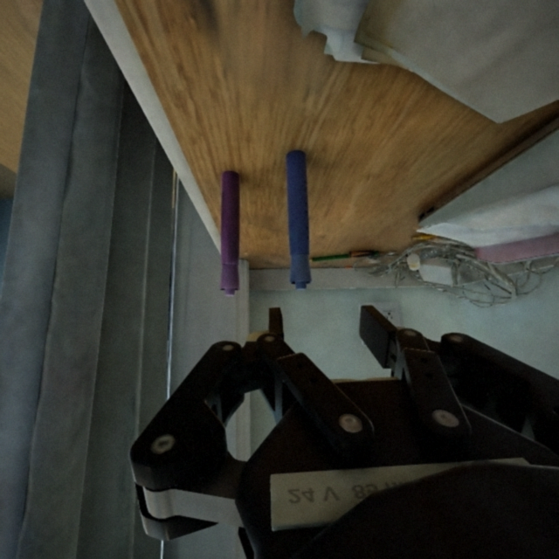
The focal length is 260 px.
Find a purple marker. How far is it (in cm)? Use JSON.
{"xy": [232, 216], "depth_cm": 24.7}
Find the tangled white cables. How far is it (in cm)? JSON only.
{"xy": [466, 256], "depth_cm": 46.6}
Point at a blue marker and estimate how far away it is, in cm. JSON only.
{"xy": [295, 164], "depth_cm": 22.4}
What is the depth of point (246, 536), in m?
0.063
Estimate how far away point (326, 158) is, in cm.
24.1
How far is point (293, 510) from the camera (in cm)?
5.4
